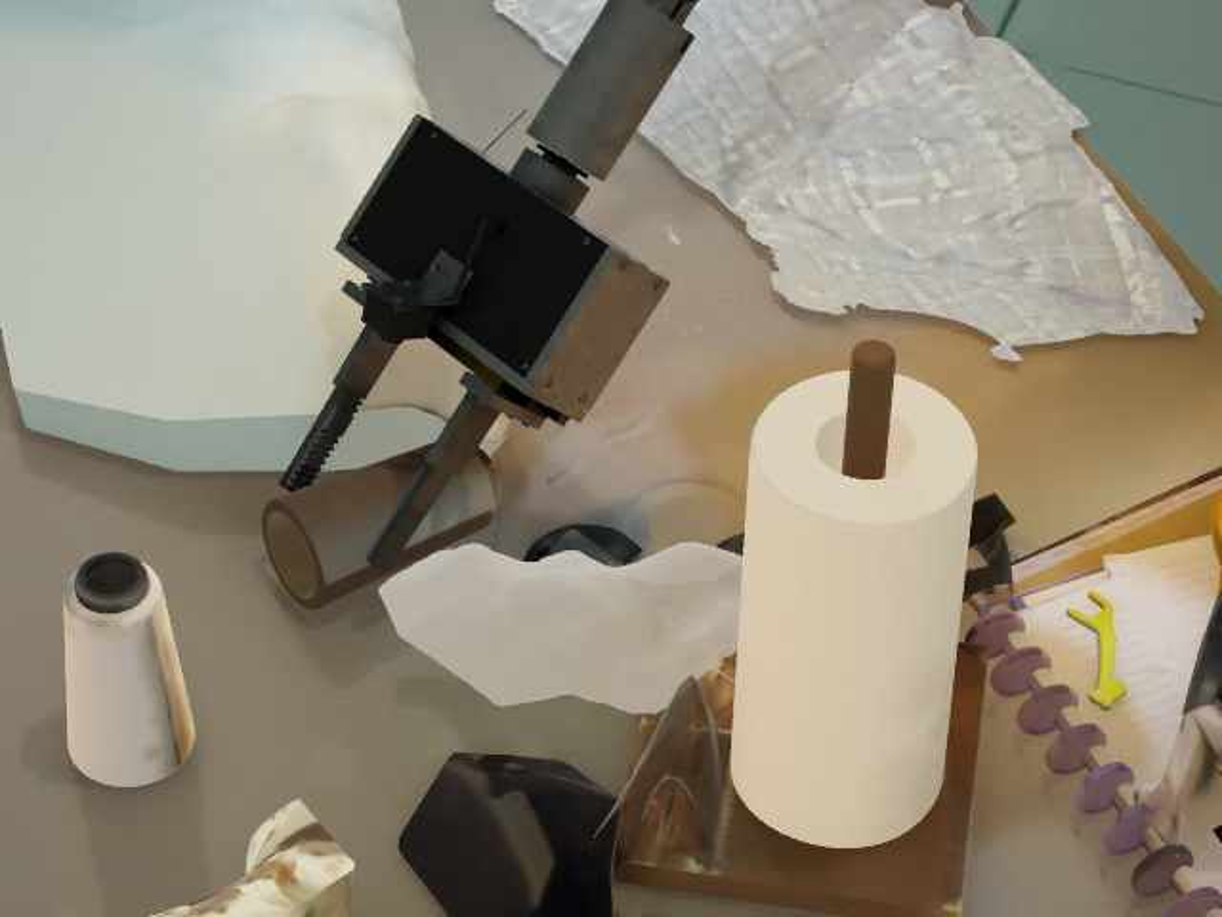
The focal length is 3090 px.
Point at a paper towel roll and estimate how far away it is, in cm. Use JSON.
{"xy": [823, 597], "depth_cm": 125.4}
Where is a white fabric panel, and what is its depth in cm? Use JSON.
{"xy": [955, 159], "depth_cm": 172.5}
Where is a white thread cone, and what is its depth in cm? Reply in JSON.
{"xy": [128, 627], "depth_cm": 133.2}
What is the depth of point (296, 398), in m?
1.509
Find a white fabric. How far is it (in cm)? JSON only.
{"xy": [464, 616], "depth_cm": 142.7}
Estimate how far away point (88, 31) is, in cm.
168.2
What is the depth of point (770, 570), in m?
1.264
